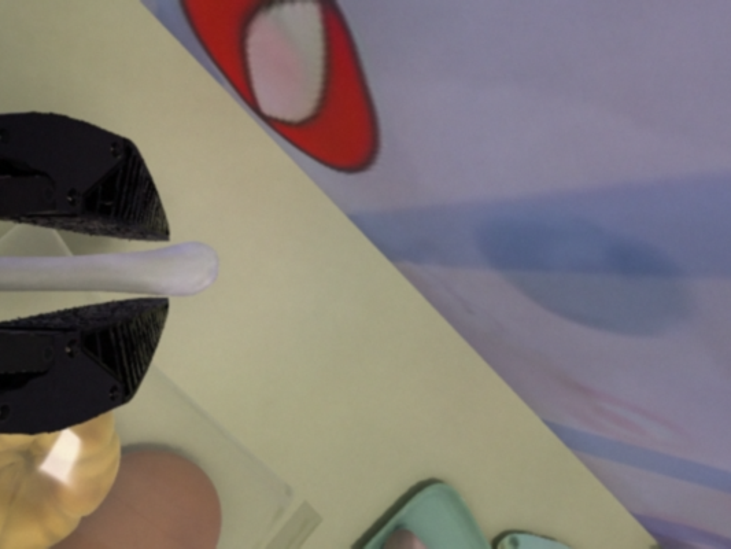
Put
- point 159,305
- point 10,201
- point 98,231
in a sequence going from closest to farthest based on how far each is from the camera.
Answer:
point 10,201
point 98,231
point 159,305

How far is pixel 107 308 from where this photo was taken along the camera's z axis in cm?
16.2

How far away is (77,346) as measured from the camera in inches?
4.87

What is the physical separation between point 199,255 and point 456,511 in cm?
34.3

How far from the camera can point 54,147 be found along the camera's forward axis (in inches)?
4.56

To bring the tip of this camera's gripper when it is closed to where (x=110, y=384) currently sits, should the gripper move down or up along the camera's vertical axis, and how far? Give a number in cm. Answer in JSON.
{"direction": "down", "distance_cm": 3.3}

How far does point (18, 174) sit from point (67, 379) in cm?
5.0

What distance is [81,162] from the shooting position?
126mm

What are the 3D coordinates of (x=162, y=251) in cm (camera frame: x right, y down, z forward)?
(-7.9, -0.9, 19.4)

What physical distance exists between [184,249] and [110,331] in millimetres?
61

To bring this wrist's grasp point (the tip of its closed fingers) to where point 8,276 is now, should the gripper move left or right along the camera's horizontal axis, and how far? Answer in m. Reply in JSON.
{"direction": "left", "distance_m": 0.050}

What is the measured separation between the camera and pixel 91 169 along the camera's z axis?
0.426ft

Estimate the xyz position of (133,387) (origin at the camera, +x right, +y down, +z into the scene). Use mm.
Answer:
(-72, 35, 155)

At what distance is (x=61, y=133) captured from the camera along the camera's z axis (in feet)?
0.39

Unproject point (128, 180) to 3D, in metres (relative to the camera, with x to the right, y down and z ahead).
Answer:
(-0.071, -0.028, 0.148)

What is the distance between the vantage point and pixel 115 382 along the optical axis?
14.3 cm

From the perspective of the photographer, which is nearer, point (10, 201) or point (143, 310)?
point (10, 201)

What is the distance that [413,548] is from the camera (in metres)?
0.38

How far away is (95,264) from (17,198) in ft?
0.29

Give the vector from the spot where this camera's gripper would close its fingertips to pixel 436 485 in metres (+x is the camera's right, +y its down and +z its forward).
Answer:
(0.138, 0.171, 0.214)

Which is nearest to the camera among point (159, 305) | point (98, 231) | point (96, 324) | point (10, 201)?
point (10, 201)

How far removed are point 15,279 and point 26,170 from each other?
0.298 feet

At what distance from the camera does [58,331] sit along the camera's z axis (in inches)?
4.95

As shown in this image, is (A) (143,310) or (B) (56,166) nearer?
(B) (56,166)

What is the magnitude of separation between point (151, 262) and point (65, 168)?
7.7cm

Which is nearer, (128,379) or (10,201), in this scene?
(10,201)

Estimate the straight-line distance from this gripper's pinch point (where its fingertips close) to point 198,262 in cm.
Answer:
1.6
